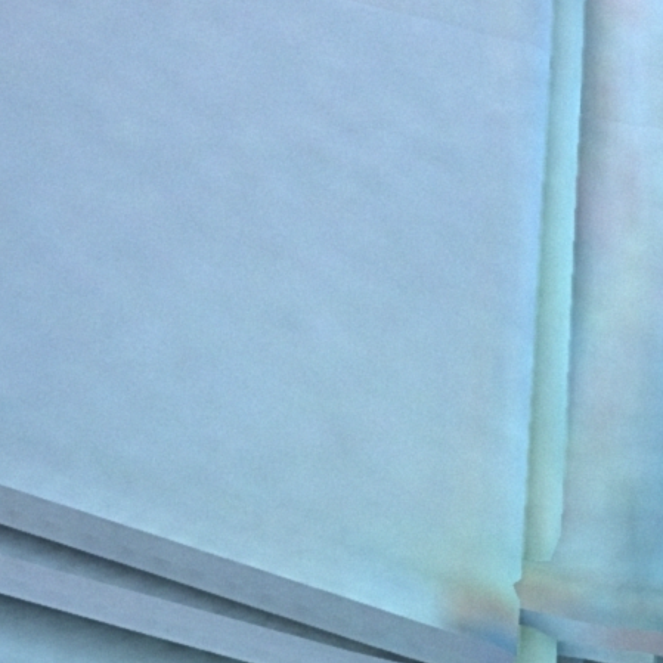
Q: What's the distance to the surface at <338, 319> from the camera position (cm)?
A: 48.0
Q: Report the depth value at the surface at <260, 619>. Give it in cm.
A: 46.3
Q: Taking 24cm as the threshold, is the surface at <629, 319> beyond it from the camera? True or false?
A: true
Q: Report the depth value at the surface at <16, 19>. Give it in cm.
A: 49.7
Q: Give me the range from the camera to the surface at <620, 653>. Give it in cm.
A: 46.1
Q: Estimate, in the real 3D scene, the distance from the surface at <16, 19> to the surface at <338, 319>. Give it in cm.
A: 4.8
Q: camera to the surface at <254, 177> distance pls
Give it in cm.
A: 49.0
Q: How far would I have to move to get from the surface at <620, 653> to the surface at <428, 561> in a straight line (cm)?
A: 2.0
